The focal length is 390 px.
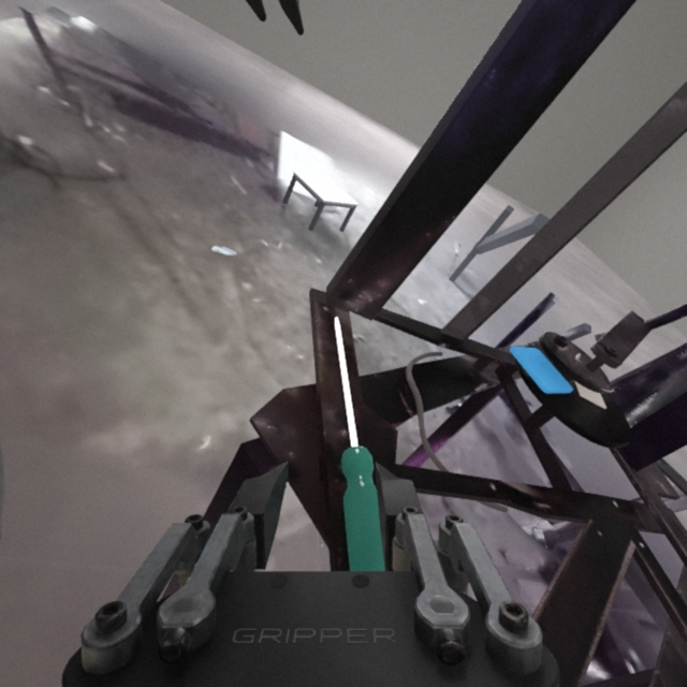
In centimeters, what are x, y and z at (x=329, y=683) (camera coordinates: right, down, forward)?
(-0.3, 6.1, 7.1)

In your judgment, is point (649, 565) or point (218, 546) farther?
point (649, 565)

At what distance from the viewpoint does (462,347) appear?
1.420 ft

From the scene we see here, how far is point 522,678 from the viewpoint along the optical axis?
0.07m

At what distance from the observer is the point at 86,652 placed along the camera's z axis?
0.234 ft

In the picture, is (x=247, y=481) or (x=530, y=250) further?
(x=530, y=250)

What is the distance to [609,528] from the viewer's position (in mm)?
341

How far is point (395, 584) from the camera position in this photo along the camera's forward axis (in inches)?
3.76

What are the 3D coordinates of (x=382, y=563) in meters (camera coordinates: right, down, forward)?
(0.019, 0.106, 0.190)

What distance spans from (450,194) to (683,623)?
0.38 meters

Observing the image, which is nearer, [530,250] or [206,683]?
[206,683]

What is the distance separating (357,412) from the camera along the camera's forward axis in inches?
11.37

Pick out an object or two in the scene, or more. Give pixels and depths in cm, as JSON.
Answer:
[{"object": "blue rectangular block", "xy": [538, 369], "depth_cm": 36.5}, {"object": "white table", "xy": [326, 192], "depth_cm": 182.5}, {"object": "round black disc", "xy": [585, 417], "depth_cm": 34.9}, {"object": "green handled screwdriver", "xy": [363, 485], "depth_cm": 22.1}]

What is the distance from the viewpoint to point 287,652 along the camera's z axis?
0.252 feet

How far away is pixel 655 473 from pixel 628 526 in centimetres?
10.1

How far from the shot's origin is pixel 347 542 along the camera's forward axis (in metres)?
0.21

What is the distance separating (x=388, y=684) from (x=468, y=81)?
0.32 metres

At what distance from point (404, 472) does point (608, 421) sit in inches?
8.55
